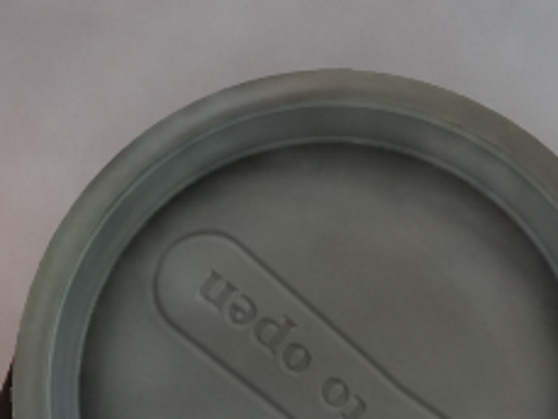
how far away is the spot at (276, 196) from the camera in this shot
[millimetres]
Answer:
about 114 millimetres
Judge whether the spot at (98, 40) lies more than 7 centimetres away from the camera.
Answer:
yes
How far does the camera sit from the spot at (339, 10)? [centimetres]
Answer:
about 16.9 centimetres
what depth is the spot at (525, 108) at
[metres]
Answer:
about 0.165 metres
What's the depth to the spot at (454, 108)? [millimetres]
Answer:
about 104 millimetres
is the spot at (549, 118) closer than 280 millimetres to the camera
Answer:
yes
